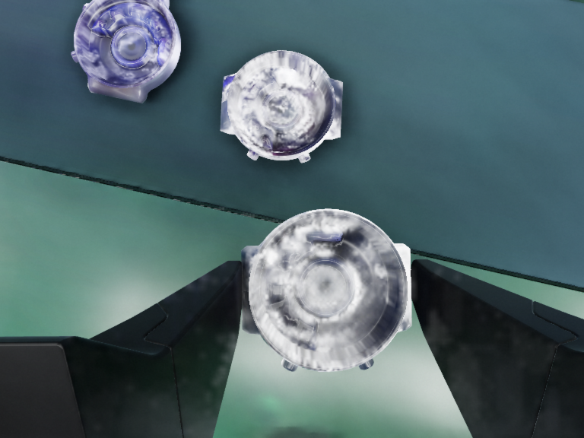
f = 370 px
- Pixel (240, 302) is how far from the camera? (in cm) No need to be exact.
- Estimated at 10 centimeters.
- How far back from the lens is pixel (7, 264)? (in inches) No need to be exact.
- It's about 6 inches away.
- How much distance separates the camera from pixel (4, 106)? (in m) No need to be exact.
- It's about 0.17 meters away.
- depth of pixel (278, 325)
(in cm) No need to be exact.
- The camera is 11 centimeters from pixel (278, 325).
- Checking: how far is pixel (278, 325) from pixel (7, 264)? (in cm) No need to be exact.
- Around 13 centimeters, point to point.
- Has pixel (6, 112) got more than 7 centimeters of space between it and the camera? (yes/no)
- yes
